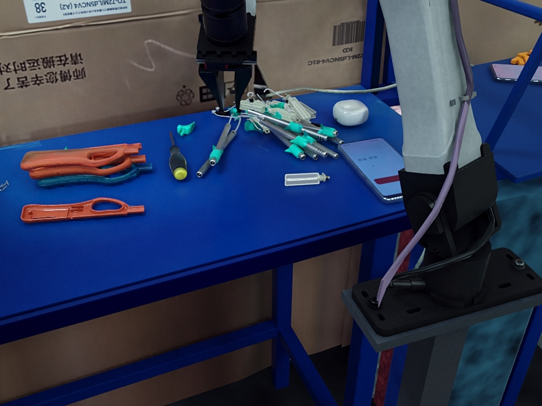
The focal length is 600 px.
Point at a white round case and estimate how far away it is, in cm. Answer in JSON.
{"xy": [349, 114], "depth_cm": 94.7}
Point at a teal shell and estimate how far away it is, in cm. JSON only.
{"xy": [95, 181], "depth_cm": 82.0}
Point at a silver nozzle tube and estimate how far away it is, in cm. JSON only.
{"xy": [217, 154], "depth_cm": 84.6}
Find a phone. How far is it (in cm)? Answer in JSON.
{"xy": [377, 163], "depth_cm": 85.6}
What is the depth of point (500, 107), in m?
1.03
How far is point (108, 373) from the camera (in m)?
1.22
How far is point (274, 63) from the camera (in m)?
1.05
